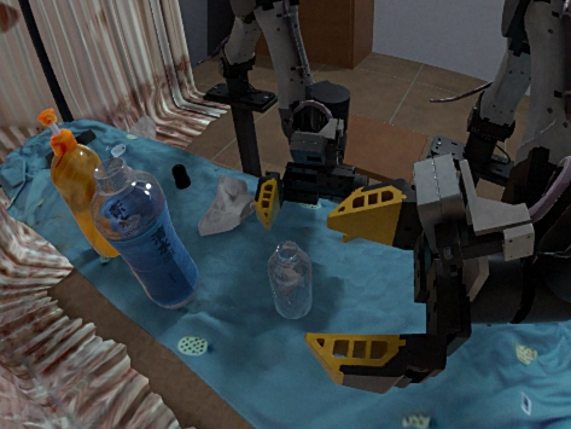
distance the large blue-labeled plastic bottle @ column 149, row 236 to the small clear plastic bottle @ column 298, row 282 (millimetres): 173
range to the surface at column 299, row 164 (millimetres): 456
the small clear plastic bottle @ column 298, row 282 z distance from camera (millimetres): 365
